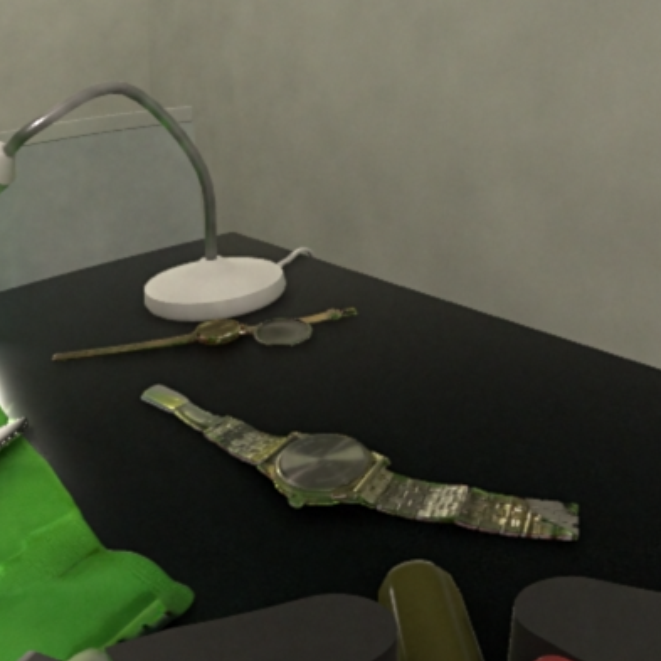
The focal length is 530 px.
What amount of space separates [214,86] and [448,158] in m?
0.929

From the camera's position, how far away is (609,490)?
0.188 m

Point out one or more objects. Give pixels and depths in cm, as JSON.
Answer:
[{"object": "gold watch", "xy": [212, 332], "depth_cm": 34.9}, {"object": "watch back cover", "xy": [281, 332], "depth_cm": 35.3}]

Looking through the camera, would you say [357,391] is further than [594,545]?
Yes

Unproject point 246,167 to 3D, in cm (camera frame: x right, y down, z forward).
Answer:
(-24.8, -46.0, 145.1)

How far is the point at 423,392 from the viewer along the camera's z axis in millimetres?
275

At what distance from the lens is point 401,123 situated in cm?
95.4

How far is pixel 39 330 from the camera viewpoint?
1.260 feet

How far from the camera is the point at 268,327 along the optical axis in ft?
1.179

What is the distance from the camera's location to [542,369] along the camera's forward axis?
285 millimetres

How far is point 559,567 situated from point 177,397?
0.205m

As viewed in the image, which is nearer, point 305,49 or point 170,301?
point 170,301

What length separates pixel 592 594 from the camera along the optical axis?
0.309 ft

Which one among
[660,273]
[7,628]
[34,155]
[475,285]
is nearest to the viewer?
[7,628]

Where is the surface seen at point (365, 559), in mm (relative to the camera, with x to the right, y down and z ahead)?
(11, 81, 175)

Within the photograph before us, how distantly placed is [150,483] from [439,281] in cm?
85.4

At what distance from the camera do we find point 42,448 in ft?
0.793

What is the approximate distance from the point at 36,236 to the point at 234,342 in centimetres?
35.3
